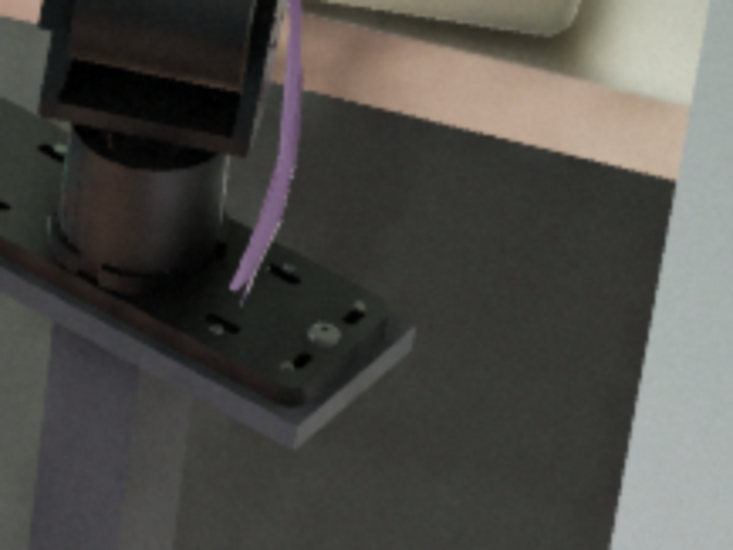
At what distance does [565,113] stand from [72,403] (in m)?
0.256

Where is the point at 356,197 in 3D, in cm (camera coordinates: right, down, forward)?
(-0.5, -4.0, 345.2)

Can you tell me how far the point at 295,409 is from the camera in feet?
8.348

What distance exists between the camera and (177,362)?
2.558 m

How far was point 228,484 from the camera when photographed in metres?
3.268

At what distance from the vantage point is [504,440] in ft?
10.882

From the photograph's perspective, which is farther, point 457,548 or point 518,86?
point 457,548

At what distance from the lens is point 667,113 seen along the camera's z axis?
2.738 meters

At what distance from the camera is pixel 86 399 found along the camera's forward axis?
8.623 ft

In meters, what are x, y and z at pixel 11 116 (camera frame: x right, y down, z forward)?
(-0.140, -0.063, 2.647)

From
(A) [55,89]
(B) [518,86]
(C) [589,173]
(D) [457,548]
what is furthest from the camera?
(C) [589,173]

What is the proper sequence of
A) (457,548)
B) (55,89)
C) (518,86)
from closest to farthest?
(55,89) < (518,86) < (457,548)

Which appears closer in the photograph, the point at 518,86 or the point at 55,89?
the point at 55,89

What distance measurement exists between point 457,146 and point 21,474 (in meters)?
0.359

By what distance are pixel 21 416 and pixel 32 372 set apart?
0.034m

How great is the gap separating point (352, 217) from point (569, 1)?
2.339ft

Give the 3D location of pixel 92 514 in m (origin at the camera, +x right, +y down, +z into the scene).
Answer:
(-0.108, 0.095, 2.659)

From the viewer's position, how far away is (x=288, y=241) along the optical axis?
3418mm

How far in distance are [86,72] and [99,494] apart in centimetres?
18.9

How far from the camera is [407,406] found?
3.328m

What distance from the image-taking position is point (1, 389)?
3.304 meters

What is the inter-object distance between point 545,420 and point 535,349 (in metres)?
0.054

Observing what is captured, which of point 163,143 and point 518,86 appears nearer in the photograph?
point 163,143
